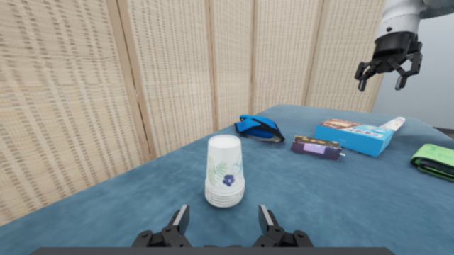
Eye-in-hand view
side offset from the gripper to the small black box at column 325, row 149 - Right by 258 mm.
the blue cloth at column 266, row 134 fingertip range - 325 mm.
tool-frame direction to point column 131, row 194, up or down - Down.
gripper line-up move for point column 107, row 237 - Left by 156 mm and down by 43 mm.
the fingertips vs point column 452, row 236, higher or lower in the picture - Higher.
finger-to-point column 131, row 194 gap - 189 mm.
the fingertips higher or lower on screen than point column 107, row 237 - Higher.
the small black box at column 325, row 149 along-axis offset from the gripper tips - 184 mm.
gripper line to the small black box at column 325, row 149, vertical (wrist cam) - Up by 43 mm.
